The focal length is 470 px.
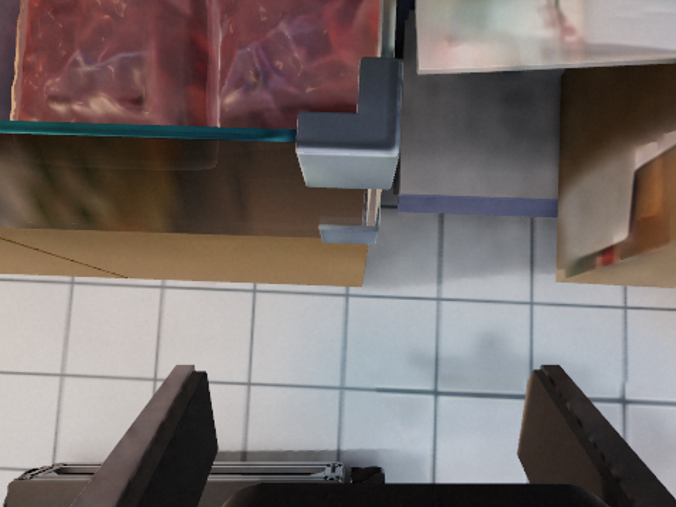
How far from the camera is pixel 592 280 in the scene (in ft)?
2.791

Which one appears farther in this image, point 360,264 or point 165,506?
point 360,264

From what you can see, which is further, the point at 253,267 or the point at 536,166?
the point at 536,166

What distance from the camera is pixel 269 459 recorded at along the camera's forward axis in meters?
0.996

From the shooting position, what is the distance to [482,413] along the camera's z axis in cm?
100.0

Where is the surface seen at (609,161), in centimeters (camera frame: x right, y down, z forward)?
(42.2, -13.9, 74.3)

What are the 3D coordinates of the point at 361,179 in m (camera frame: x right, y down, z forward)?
(0.012, -0.034, 0.233)

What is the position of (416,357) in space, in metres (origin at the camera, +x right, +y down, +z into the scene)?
(0.177, 0.234, 1.030)

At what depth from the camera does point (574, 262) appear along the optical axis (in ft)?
2.706

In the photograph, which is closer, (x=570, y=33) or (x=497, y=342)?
(x=570, y=33)

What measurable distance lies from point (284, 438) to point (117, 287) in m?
0.508

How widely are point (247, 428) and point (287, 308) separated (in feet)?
0.907

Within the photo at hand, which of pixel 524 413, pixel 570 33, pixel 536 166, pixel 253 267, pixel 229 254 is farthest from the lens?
pixel 536 166

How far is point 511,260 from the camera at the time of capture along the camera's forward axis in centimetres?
106.7

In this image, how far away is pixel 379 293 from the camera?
3.484ft

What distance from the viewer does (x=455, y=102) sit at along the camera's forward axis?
0.973 m

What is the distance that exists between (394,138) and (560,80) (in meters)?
0.923

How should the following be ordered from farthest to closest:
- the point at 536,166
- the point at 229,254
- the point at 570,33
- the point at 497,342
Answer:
the point at 497,342 → the point at 536,166 → the point at 229,254 → the point at 570,33

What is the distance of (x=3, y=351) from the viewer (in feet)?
3.493

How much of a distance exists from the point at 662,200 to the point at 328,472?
25.54 inches

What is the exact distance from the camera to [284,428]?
3.309ft

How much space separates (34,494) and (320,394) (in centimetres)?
53.8

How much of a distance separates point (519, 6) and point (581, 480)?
43.2 centimetres
